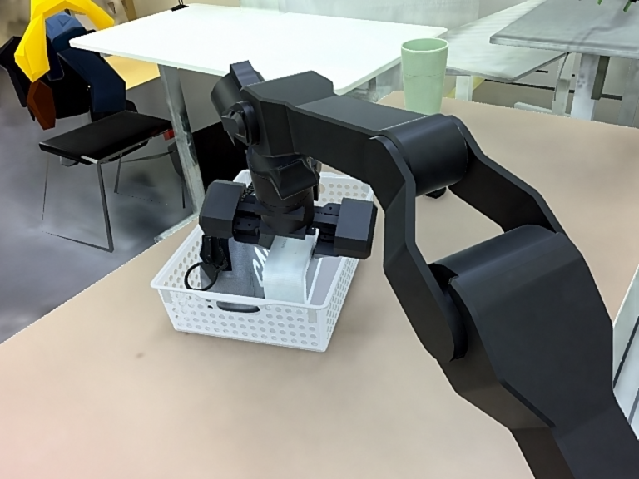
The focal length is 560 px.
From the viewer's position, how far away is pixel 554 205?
0.842 m

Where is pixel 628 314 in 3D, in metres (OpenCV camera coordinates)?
(0.465, 0.113, 0.843)

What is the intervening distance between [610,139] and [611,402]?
0.887 metres

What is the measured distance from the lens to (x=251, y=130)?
0.432 metres

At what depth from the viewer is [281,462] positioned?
0.522 meters

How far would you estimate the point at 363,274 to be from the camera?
0.744 m

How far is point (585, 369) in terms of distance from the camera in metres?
0.251

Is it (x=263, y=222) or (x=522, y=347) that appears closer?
(x=522, y=347)

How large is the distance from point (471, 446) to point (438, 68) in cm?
71.6

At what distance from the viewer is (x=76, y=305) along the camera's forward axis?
738mm

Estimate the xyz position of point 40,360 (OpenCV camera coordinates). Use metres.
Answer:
(-0.329, 0.143, 0.659)

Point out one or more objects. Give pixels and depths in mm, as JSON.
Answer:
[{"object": "green cup", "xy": [428, 80], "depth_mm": 1030}, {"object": "white basket", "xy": [190, 312], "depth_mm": 652}]

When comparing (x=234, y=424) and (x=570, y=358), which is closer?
(x=570, y=358)

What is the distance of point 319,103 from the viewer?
1.266ft

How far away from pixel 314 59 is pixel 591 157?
2.841 feet

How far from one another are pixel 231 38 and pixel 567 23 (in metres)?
1.140

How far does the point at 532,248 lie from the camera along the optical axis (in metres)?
0.262

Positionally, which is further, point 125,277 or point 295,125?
point 125,277
